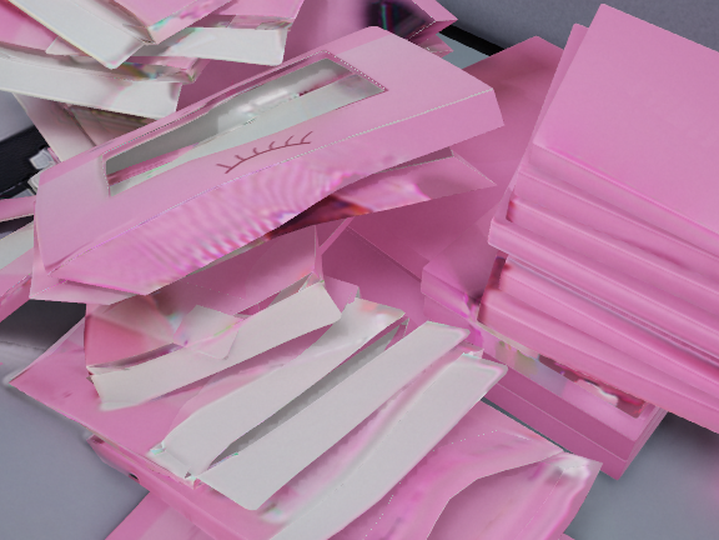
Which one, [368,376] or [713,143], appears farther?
[713,143]

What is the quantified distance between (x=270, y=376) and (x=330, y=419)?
4.7 cm

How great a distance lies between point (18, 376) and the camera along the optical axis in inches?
21.27

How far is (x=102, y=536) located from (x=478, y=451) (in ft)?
0.745

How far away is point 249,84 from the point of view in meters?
0.633

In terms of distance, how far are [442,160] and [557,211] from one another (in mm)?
70

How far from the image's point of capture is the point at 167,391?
0.442 meters

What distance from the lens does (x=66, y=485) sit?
1.665ft

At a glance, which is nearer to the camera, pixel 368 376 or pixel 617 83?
pixel 368 376

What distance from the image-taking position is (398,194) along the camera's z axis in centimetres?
44.1

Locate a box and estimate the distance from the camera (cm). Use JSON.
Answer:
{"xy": [588, 206], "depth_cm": 44.6}

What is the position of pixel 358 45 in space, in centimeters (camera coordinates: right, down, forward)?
(0.0, -14.1, 53.3)

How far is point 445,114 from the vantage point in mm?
429

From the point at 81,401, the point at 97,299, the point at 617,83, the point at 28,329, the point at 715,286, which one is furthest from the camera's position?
the point at 28,329

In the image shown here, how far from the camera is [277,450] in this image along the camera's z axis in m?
0.400

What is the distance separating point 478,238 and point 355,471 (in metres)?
0.210

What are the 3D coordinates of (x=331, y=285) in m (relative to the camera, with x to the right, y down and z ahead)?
(-0.017, 0.009, 0.502)

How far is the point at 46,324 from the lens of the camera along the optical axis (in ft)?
1.953
